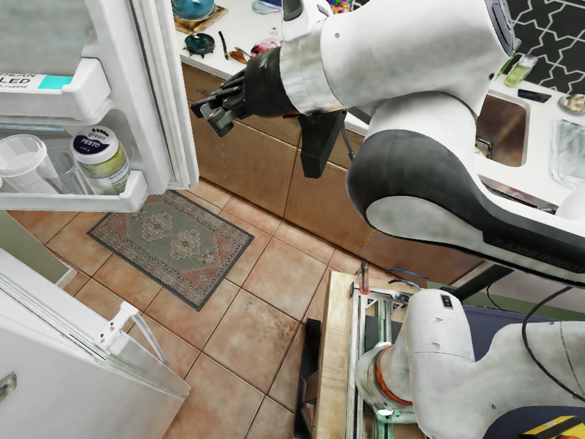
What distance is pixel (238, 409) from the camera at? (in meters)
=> It's roughly 1.53 m from the lens.
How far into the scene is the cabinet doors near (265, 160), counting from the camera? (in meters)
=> About 1.61 m from the camera.
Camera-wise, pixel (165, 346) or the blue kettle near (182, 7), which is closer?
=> The nearer one is the blue kettle near (182, 7).
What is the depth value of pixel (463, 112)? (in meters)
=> 0.29 m or so.
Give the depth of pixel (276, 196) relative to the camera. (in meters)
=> Somewhere near 1.81 m.
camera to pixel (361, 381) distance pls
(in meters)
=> The depth is 0.93 m.
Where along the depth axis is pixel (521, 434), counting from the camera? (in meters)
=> The depth is 0.78 m.
